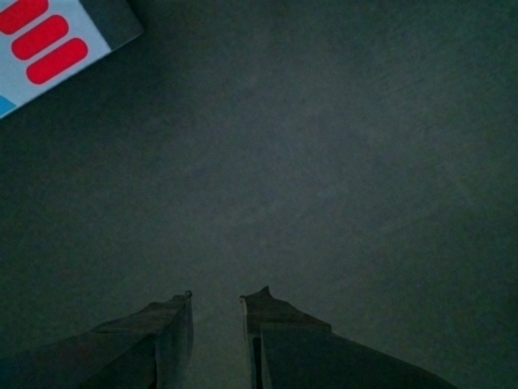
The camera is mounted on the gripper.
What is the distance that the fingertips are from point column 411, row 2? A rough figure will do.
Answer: around 12 cm
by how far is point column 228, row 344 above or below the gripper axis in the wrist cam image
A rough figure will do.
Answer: down: 8 cm
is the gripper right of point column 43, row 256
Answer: yes
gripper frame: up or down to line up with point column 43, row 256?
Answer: down
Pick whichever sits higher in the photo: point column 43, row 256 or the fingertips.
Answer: point column 43, row 256
